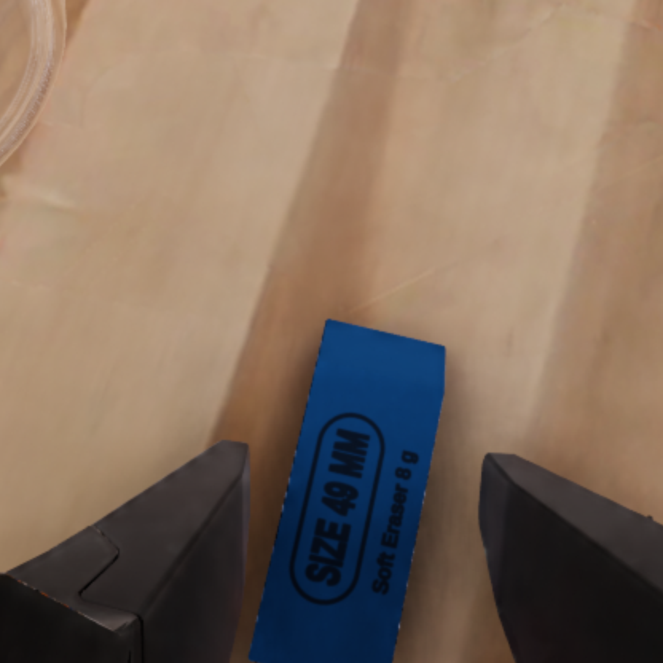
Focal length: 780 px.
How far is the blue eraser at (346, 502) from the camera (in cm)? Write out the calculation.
Real size ≈ 1.9 cm
Edge pixels: (286, 489), (419, 519)
Size in the image = √((419 − 286)² + (519 − 489)²) = 136 px
Distance = focal length × real size / size in the image = 780 × 1.9 / 136 = 10.9 cm
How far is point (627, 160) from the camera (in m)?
0.132
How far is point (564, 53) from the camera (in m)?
0.136
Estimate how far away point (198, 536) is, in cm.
7.2
